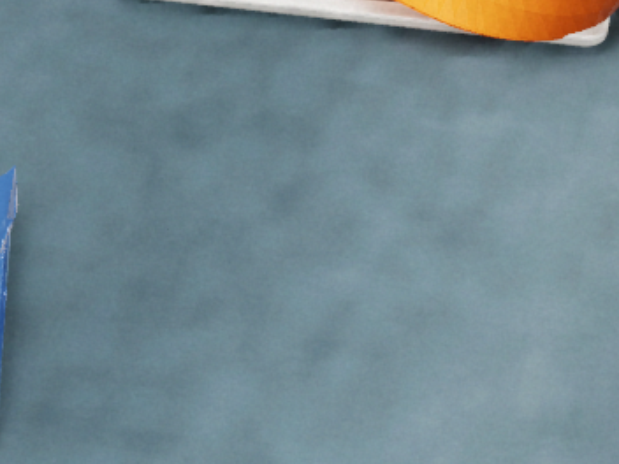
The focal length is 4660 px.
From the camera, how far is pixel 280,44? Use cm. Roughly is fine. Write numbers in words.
Ninety-two centimetres.
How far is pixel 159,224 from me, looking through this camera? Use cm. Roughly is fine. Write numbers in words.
Eighty-eight centimetres.
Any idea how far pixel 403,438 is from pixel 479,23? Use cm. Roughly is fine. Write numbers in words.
Twelve centimetres.
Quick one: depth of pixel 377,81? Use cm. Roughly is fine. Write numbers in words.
Ninety-one centimetres.
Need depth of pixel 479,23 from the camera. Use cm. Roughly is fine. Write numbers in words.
Ninety-two centimetres.
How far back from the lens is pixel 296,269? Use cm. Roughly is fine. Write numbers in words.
Eighty-seven centimetres.
